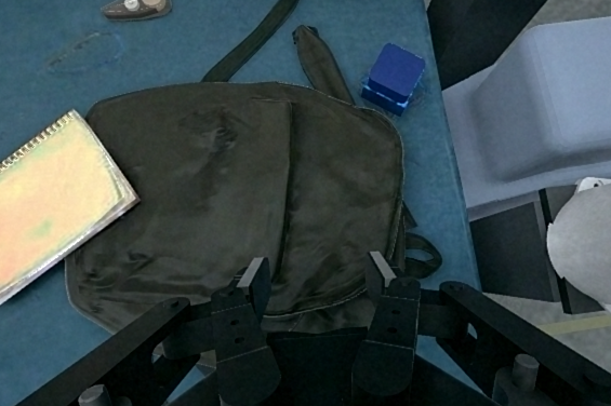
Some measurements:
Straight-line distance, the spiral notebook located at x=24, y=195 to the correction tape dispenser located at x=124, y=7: 28.1 centimeters.
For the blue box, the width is 6.0 centimeters.
